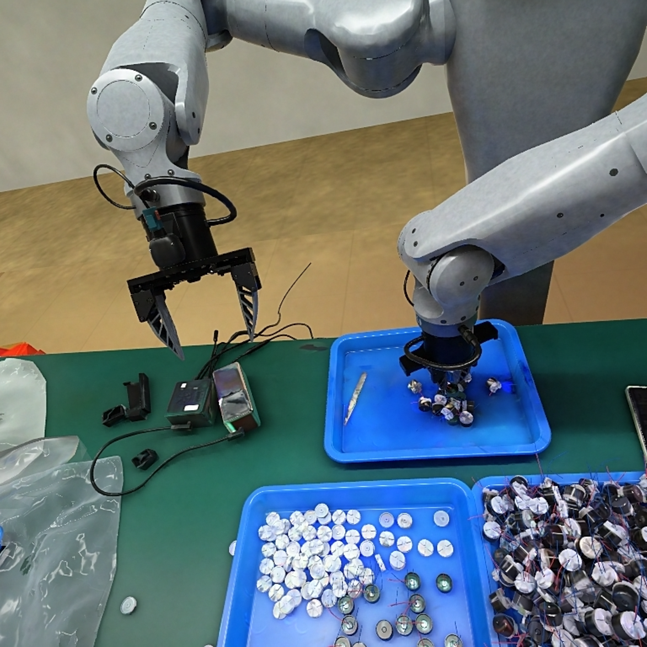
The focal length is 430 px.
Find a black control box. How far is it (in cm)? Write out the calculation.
Pixel: (196, 412)
Edge pixels: (186, 380), (195, 427)
Span in pixels = √((195 − 186)² + (427 − 380)²) = 48 px
Actual span ≈ 9.0 cm
Depth = focal length × actual span ÷ span in pixels = 430 × 9.0 ÷ 48 = 80.6 cm
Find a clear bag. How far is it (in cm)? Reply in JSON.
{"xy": [25, 461], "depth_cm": 50.6}
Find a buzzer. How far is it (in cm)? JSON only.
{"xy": [625, 626], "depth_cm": 36.7}
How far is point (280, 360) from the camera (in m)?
0.862
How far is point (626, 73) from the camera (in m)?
0.519
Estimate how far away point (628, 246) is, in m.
1.919
